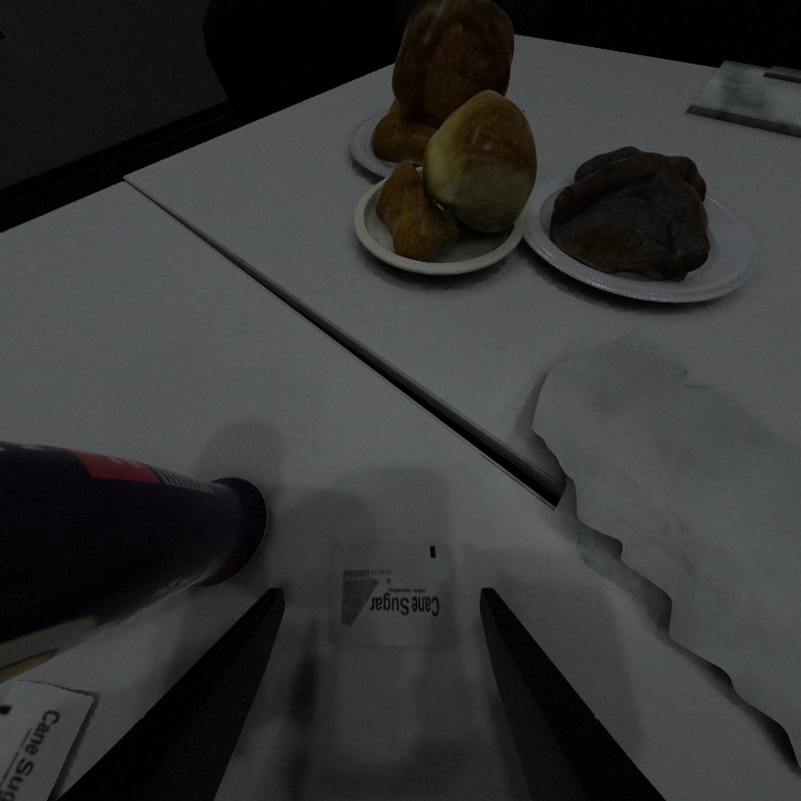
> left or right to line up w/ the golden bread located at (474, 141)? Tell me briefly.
Hmm, right.
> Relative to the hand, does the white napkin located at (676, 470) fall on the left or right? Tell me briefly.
Right, that's it.
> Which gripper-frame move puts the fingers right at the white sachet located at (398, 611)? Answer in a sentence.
That's 6 millimeters right, 28 millimeters down and 14 millimeters forward.
